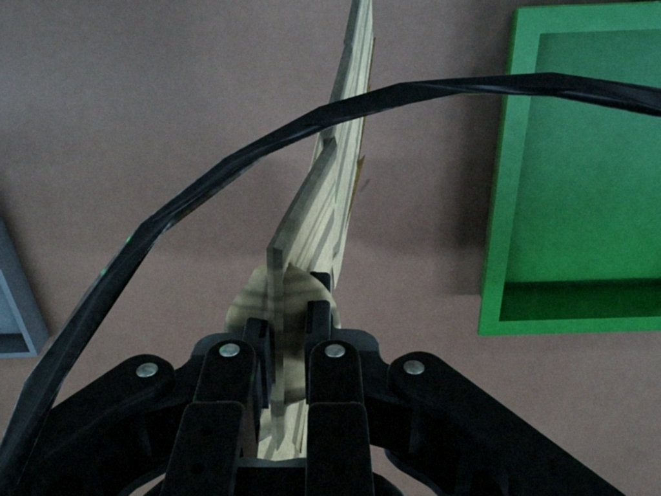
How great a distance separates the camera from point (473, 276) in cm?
75.0

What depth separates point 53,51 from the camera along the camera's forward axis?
0.602m

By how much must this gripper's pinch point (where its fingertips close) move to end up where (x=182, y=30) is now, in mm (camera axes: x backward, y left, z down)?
(-406, 137, -235)

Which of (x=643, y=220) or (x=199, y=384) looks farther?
(x=643, y=220)

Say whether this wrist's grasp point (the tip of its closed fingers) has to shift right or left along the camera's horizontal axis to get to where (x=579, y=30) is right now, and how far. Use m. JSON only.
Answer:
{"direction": "right", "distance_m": 0.234}

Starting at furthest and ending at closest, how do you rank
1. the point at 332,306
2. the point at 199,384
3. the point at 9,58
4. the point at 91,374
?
the point at 91,374, the point at 9,58, the point at 332,306, the point at 199,384

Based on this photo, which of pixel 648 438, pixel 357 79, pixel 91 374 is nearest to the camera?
pixel 357 79

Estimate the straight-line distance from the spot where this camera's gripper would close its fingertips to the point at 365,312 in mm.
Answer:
600

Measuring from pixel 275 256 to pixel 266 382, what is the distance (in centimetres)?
3.4

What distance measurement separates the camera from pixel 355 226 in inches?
27.98

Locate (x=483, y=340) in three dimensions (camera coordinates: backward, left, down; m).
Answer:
(-0.805, -0.209, 0.126)

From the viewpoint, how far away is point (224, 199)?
2.269ft

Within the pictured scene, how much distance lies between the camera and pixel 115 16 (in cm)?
58.4

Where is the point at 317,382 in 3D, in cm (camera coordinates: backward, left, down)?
(-13.0, 0.3, 3.0)

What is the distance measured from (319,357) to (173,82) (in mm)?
545

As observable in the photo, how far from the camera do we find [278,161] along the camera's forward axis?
0.666 meters

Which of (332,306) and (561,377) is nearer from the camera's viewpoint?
(332,306)

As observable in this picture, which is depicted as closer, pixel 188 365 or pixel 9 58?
pixel 188 365

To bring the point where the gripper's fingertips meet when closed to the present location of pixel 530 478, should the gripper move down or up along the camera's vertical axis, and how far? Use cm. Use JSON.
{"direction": "down", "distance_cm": 2.6}

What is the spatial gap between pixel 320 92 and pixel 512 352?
0.450 m

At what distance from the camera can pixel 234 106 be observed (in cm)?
63.2

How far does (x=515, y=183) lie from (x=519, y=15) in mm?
166

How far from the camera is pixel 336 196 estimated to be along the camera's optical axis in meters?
0.231

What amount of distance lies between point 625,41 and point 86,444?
63.7cm

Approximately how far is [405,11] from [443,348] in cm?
44.6

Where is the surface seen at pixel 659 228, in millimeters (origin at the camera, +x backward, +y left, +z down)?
(-708, -396, -23)

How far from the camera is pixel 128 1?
577mm
